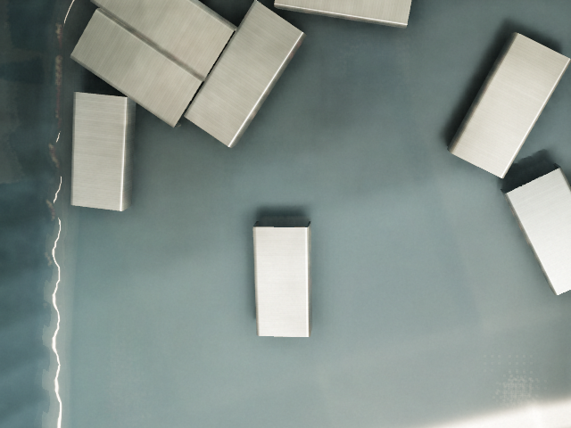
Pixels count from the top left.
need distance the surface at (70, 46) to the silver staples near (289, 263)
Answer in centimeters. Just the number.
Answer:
7.1
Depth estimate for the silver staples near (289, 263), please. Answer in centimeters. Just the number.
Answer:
15.6
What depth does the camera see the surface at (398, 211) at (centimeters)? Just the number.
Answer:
15.7
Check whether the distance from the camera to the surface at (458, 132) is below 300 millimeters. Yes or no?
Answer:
Yes
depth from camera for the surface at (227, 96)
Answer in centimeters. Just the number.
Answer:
15.0
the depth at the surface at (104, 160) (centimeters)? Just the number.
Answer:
15.6
